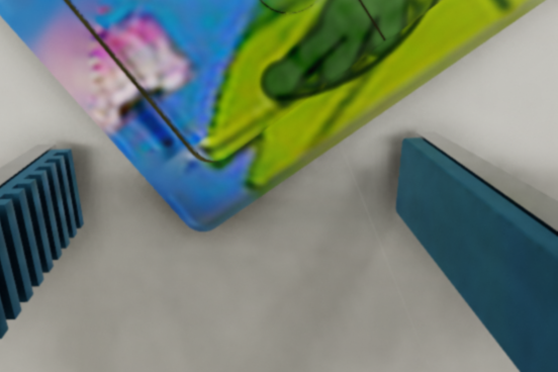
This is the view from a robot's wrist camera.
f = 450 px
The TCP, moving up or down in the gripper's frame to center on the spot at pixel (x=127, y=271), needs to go 1.1 inches down.
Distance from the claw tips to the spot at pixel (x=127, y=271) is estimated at 1.5 inches.
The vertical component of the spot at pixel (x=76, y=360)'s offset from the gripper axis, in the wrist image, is 2.2 inches down.
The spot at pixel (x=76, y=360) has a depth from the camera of 4.6 inches.
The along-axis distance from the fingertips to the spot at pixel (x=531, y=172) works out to 0.4 inches.
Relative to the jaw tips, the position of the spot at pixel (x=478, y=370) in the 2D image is lower.
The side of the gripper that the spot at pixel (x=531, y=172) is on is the right.
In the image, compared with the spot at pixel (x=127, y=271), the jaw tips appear higher.
